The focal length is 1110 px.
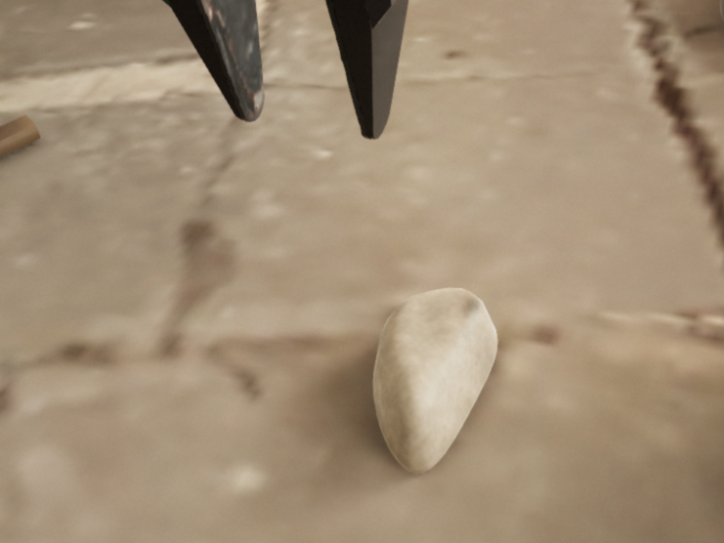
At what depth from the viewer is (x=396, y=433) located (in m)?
0.25

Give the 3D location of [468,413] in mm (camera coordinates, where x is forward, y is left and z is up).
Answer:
(264, -25, -34)

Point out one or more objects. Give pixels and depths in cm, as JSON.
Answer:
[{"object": "beige stone", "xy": [412, 380], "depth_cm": 25.1}]

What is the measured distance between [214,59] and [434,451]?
3.96 inches

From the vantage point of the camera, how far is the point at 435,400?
9.90 inches

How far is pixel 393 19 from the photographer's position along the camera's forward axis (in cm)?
20.2

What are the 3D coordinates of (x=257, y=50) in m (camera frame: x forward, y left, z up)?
(0.227, 0.021, 0.045)

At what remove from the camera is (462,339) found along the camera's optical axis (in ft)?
0.86

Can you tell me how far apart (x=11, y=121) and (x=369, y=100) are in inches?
8.39

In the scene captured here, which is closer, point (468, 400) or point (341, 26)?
point (341, 26)

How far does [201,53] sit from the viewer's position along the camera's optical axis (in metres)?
0.22

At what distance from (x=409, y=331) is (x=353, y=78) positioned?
3.10 inches

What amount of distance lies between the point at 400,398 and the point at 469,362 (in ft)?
0.07

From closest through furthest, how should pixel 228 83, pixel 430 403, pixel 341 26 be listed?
1. pixel 341 26
2. pixel 228 83
3. pixel 430 403

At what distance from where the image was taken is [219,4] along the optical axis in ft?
0.69

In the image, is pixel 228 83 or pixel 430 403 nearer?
pixel 228 83

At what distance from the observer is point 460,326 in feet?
0.87

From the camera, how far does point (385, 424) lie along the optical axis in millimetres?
259
